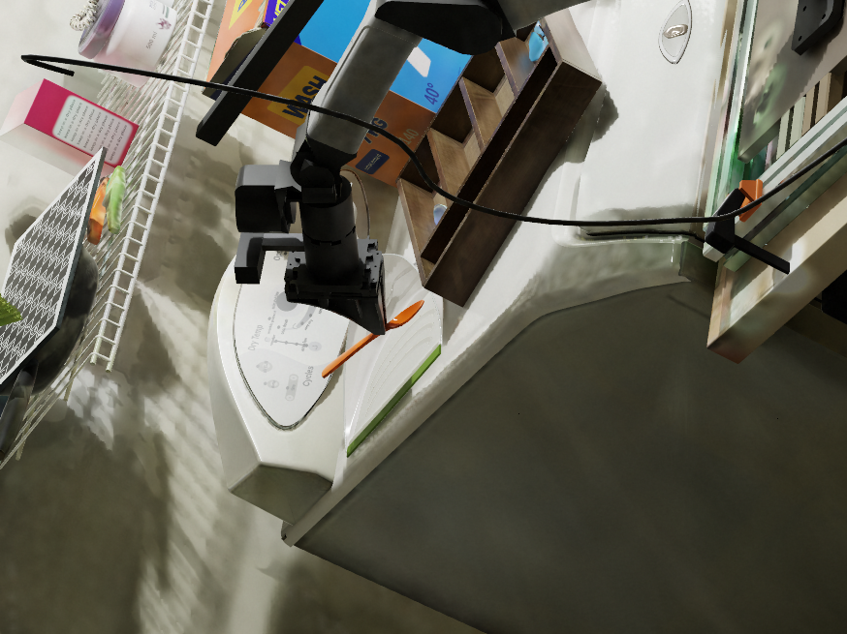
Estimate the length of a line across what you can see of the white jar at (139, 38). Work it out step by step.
Physical size ≈ 6.7 cm
Edge pixels: (115, 26), (165, 51)
Size in the image = √((165 − 115)² + (51 − 26)²) = 56 px
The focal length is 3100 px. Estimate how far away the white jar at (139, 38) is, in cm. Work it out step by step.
Distance from the camera = focal length × physical size / size in the image = 3100 × 6.7 / 56 = 370.9 cm
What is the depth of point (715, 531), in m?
3.37
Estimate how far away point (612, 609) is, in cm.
352.0
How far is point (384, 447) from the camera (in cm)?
334.9
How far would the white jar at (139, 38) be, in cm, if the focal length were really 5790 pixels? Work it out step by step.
Distance from the camera = focal length × physical size / size in the image = 5790 × 6.7 / 56 = 692.7 cm
